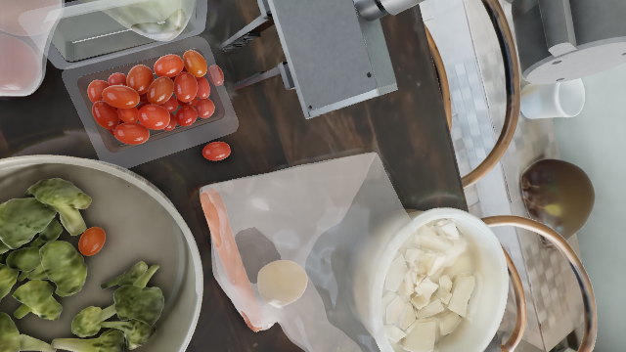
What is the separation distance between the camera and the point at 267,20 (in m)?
0.345

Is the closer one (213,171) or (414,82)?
(213,171)

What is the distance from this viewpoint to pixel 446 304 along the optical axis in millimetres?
511

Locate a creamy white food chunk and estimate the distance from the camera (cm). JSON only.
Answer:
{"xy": [422, 334], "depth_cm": 49.4}

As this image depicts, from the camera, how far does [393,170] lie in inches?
21.20

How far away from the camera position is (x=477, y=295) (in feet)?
1.736

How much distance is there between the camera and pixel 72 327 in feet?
1.172

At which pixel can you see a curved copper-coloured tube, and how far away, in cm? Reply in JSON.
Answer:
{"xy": [527, 222], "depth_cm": 74.8}

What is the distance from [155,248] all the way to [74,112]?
173mm

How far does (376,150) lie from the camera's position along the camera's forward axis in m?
0.525

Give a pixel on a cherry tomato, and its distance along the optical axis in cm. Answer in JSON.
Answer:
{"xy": [162, 119], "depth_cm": 36.8}

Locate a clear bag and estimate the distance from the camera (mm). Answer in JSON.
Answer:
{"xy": [322, 259], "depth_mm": 458}

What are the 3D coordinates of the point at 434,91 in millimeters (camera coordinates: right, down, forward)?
(198, -138, 565)

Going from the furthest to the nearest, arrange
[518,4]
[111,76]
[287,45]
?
[111,76] > [287,45] > [518,4]

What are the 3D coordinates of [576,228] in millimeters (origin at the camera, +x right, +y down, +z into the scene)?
(1153, 229, 1517)

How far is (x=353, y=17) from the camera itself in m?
0.283

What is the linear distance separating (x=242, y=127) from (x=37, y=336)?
31.6 cm

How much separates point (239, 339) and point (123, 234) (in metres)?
0.198

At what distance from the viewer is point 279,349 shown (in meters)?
0.475

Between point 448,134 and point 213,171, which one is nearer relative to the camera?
point 213,171

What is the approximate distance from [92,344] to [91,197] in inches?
6.02
